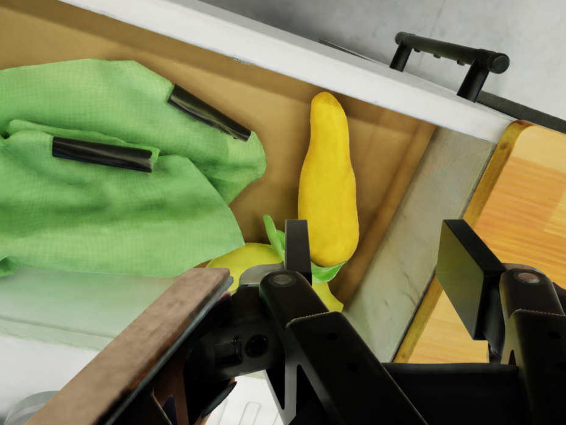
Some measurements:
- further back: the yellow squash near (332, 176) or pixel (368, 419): The yellow squash near (332, 176)
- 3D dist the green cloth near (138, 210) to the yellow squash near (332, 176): 11 cm
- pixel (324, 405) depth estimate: 8 cm
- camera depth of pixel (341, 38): 75 cm
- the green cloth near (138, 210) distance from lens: 27 cm
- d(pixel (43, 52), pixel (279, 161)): 14 cm
